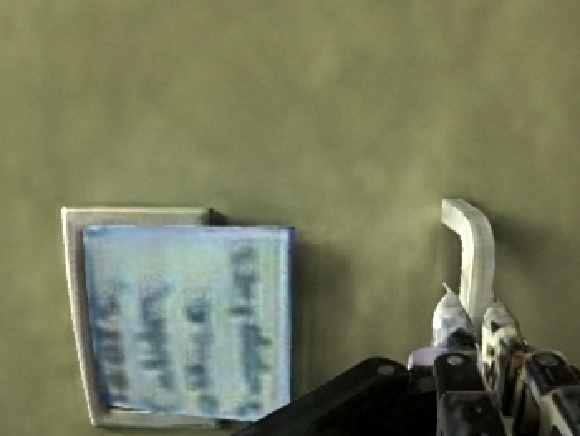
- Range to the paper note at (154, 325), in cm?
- I'd say 17.2 centimeters.
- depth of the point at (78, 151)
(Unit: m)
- Roughly 0.162 meters.
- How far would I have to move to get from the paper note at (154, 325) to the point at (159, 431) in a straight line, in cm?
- About 4.9 centimeters apart.
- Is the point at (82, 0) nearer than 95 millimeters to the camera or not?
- No
